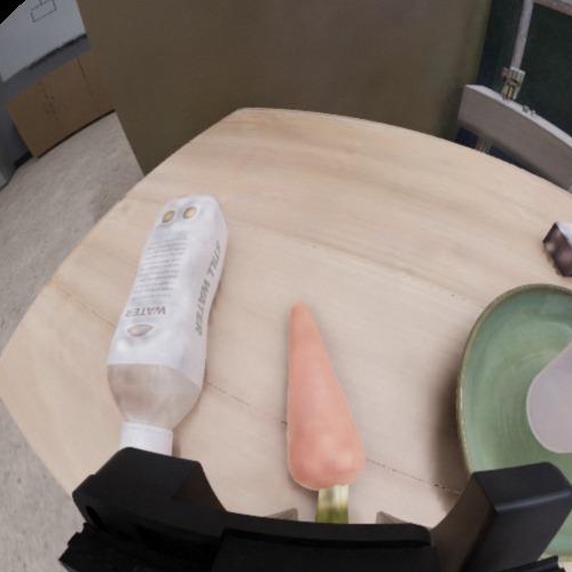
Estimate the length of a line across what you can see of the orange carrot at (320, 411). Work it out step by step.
True size ≈ 3.5 cm
Edges: (287, 413), (349, 410)
Apparent size = sqrt((349 - 287)^2 + (413 - 410)^2) = 62 px
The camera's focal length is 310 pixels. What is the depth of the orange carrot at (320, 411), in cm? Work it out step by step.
Depth = focal length * true size / apparent size = 310 * 3.5 / 62 = 17.5 cm
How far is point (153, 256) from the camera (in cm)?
19.3
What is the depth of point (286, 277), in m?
0.248
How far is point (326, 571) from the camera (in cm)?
3.0
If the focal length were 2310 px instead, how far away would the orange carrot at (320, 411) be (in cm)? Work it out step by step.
Depth = focal length * true size / apparent size = 2310 * 3.5 / 62 = 130.4 cm
